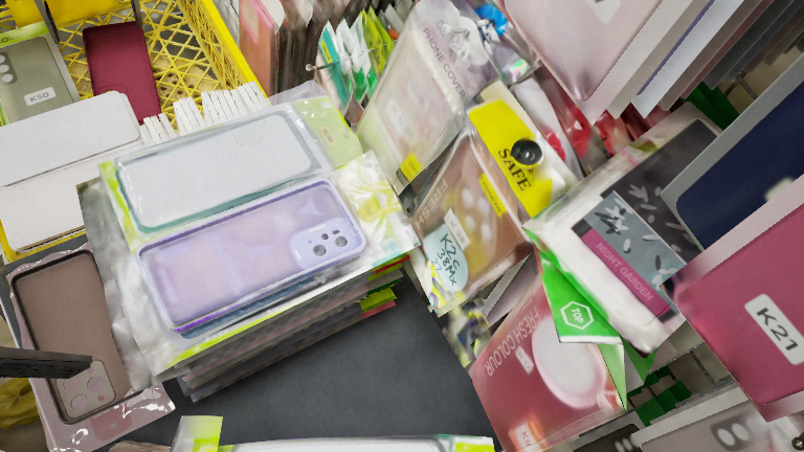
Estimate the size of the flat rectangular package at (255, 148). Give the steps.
True size ~ 19.9 cm
Edge pixels: (130, 196), (340, 117)
Size in pixels = sqrt((340 - 130)**2 + (196 - 117)**2) = 224 px
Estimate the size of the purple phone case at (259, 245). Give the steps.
True size ~ 17.4 cm
Edge pixels: (150, 293), (347, 207)
Size in pixels = sqrt((347 - 150)**2 + (293 - 207)**2) = 215 px
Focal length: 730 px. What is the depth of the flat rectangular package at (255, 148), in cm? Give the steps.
Depth = focal length * true size / size in pixels = 730 * 19.9 / 224 = 64.9 cm
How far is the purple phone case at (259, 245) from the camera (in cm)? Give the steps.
Depth = focal length * true size / size in pixels = 730 * 17.4 / 215 = 59.1 cm
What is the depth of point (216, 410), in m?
0.680
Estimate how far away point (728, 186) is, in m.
0.355
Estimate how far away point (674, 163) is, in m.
0.480
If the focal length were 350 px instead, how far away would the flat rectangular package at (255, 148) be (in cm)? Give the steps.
Depth = focal length * true size / size in pixels = 350 * 19.9 / 224 = 31.1 cm
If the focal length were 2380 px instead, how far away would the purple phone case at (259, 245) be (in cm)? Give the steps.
Depth = focal length * true size / size in pixels = 2380 * 17.4 / 215 = 192.6 cm
